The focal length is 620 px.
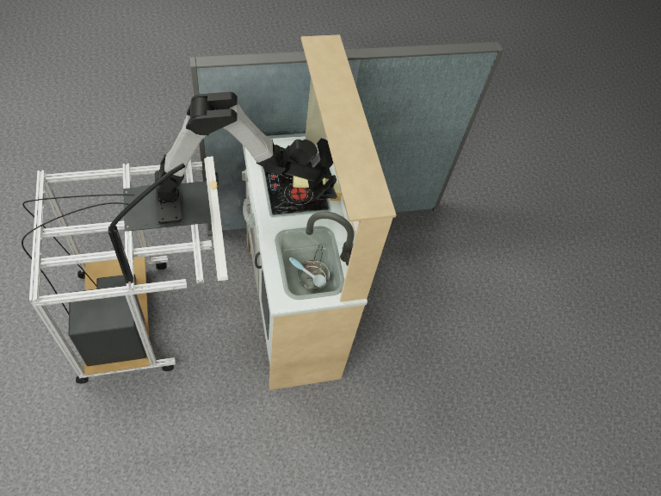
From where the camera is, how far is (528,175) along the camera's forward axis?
2.998m

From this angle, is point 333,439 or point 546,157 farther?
point 546,157

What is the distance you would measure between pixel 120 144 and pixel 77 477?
1.478 metres

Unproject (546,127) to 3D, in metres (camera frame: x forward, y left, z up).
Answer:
(3.191, -1.119, 0.623)

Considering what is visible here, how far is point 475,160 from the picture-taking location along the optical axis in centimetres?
301.4

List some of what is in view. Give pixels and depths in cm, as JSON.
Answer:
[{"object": "silver metal pan", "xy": [307, 282], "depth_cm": 187.9}]

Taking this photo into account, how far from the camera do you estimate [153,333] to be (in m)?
2.351

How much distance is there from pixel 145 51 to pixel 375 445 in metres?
2.285

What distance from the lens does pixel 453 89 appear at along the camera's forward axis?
218.8 centimetres

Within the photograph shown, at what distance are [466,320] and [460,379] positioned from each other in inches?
10.22

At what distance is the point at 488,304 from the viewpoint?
2.576m

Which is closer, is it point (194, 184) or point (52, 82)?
point (194, 184)

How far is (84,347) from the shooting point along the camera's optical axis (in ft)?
6.677

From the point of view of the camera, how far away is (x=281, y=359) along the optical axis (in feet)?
6.731

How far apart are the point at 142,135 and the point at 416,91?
4.548 ft

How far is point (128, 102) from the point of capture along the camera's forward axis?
117.55 inches

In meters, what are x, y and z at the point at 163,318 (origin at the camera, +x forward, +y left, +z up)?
(2.390, 0.647, -0.273)
